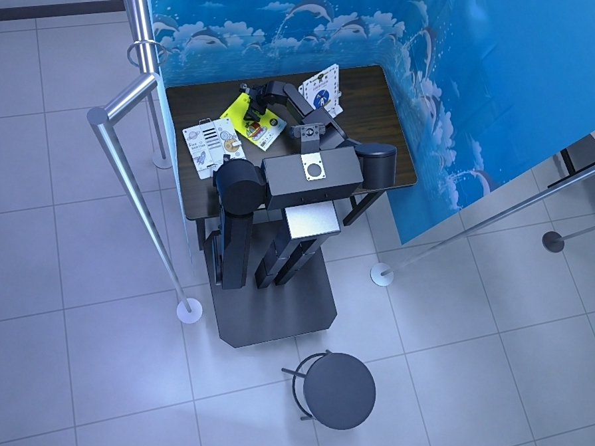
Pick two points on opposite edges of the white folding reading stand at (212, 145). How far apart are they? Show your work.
True span ≈ 21.0 cm
Endpoints: (191, 154), (237, 136)
Span in pixels = √((237 − 191)² + (154 − 136)²) = 49 px
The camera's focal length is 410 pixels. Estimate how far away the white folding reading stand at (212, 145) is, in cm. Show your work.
Distance = focal length × true span / span in pixels = 410 × 21.0 / 49 = 175.7 cm
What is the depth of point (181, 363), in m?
2.181
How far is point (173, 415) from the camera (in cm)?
211.4
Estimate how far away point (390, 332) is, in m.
2.337
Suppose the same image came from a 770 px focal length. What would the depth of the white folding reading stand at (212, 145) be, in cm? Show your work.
Distance = focal length × true span / span in pixels = 770 × 21.0 / 49 = 330.0 cm
